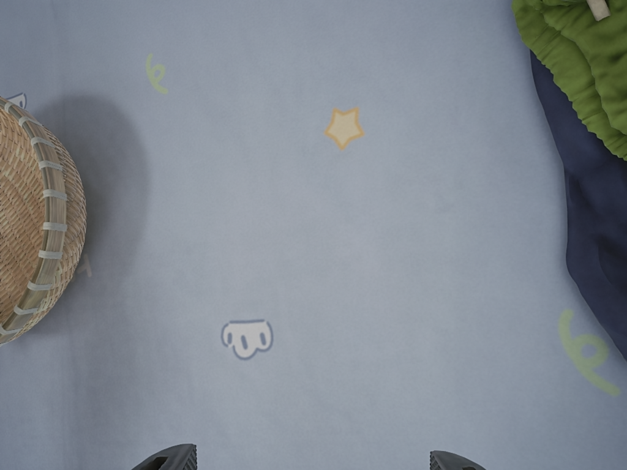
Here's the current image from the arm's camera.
- estimated depth of the spot at 131,265: 40.4 cm
- the spot at 534,429 distance from the spot at 123,388: 35.9 cm
- range to the spot at 18,412: 44.0 cm
- farther from viewpoint the spot at 255,450 vs the spot at 123,388: The spot at 123,388
- measured distance the spot at 18,412 to the spot at 449,267: 48.8 cm
- lens-to-spot at 449,267 distance: 29.2 cm
